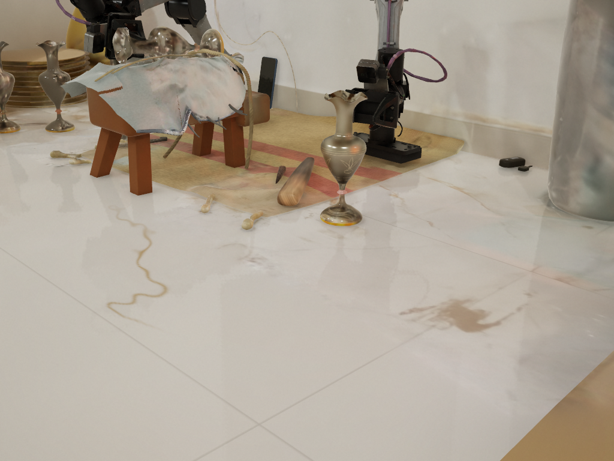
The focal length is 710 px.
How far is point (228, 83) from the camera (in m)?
1.617
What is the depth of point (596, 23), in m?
1.300
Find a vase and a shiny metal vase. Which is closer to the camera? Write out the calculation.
Vase: pixel (160, 41), depth ≈ 157.0 cm
Shiny metal vase: pixel (348, 148), depth ≈ 131.6 cm
Depths: 131.6 < 157.0
Closer to the camera: shiny metal vase
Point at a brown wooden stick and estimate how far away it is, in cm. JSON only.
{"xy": [288, 194], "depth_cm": 144.9}
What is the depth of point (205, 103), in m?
1.557
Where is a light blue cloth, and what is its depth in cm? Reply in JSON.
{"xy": [218, 84], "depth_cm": 159.7}
